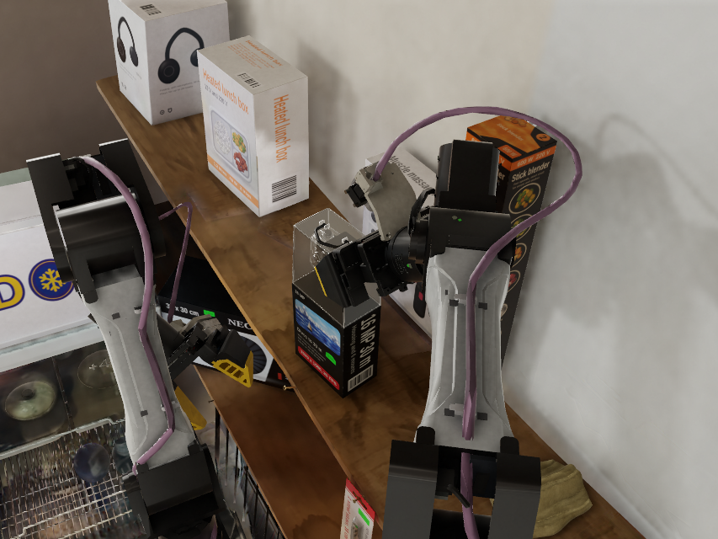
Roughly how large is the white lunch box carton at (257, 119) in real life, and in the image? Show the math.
Physical size ≈ 29.6 cm
Edges: (249, 35), (267, 214)
Size in pixels = √((267 − 249)² + (214 − 35)²) = 180 px
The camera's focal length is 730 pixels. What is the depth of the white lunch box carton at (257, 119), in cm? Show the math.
Distance = focal length × physical size / size in pixels = 730 × 29.6 / 180 = 120.0 cm
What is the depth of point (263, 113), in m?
1.114
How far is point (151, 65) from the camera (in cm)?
136.9
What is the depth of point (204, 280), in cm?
140.2
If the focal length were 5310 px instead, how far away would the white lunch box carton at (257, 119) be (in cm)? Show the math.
Distance = focal length × physical size / size in pixels = 5310 × 29.6 / 180 = 873.2 cm
